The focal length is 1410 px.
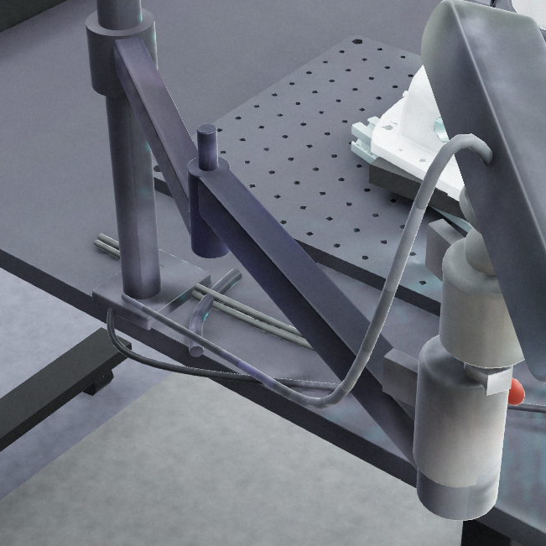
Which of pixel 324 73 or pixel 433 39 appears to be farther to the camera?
pixel 324 73

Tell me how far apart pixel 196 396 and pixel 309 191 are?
108.9cm

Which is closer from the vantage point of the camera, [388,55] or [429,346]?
[429,346]

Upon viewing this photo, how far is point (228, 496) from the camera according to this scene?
1992mm

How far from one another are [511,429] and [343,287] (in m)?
0.185

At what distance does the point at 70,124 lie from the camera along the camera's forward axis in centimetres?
122.9

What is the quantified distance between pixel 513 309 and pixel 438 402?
9.9 cm

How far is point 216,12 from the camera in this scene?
4.604 feet

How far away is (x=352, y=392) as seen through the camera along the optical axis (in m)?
0.604

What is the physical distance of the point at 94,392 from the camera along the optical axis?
2156 millimetres

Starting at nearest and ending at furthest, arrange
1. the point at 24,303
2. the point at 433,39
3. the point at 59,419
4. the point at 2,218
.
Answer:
the point at 433,39
the point at 2,218
the point at 59,419
the point at 24,303

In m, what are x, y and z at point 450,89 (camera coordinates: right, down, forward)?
(0.062, -0.064, 0.490)

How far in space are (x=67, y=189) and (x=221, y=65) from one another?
0.791ft

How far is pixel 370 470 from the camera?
203.0cm

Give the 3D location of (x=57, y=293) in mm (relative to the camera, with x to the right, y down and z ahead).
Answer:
(-162, 16, 1059)

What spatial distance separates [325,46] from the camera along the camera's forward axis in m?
1.343

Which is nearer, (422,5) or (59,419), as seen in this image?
(422,5)

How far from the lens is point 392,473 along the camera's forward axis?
2.974 feet

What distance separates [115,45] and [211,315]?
22.4 centimetres

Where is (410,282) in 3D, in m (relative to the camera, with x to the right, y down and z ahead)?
(0.100, 0.007, 1.021)

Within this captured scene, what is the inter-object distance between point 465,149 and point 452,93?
26 millimetres

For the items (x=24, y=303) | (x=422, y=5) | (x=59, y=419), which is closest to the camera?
(x=422, y=5)

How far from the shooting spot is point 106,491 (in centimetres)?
200.4
